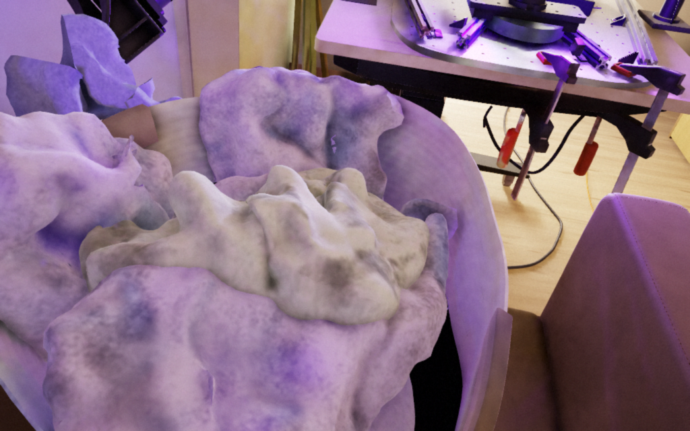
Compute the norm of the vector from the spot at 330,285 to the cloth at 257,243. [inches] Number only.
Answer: 2.1
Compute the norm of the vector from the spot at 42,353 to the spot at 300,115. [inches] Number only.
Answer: 12.1
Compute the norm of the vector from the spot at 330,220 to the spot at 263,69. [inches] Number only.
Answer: 8.9
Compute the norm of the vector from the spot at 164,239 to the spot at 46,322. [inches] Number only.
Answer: 4.1
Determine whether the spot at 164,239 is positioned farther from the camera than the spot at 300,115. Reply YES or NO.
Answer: NO
